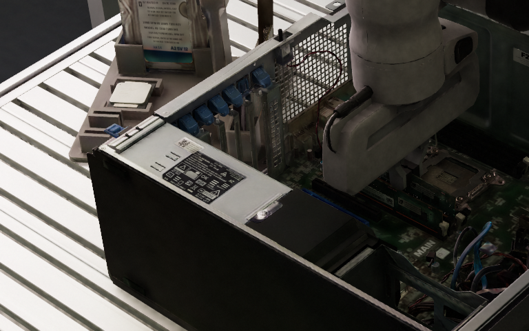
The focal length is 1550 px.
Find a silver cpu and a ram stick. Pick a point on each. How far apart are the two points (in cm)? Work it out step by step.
Silver cpu: at (137, 93), depth ≈ 176.8 cm
Ram stick: at (430, 217), depth ≈ 152.4 cm
Offset in the image plane ≈ 33.5 cm
Depth offset = 176.8 - 152.4 = 24.4 cm
Distance = √(offset in the image plane² + depth offset²) = √(33.5² + 24.4²) = 41.4 cm
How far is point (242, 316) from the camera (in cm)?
139.7
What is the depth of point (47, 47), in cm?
343.4
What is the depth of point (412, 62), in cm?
142.4
